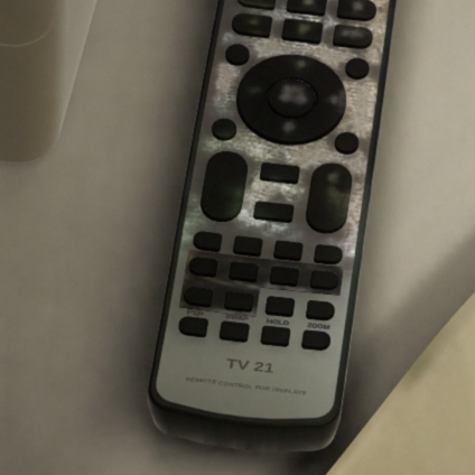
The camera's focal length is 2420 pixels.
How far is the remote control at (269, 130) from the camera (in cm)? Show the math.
Real size ≈ 5.0 cm
Endpoints: (195, 120), (377, 146)
Size in the image = √((377 - 195)² + (146 - 120)²) = 184 px
Depth = focal length · real size / size in the image = 2420 · 5.0 / 184 = 65.8 cm
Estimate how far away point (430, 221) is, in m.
0.67
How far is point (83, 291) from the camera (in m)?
0.64
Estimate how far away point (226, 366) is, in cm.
61.3
